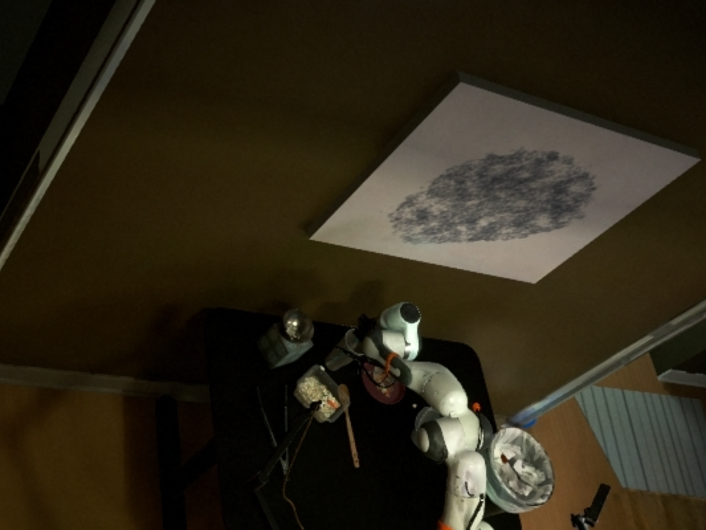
Prompt: does pixel (x=62, y=286) exceed 7 feet in distance from the camera
Response: yes

Prompt: does the clear plastic box @ (x=323, y=380) exceed 20 feet in distance from the camera
Response: no

Prompt: does the silver metal bowl @ (x=294, y=316) exceed 6 feet in distance from the camera
Response: yes

Prompt: does pixel (x=184, y=134) exceed 12 feet in distance from the camera
Response: no

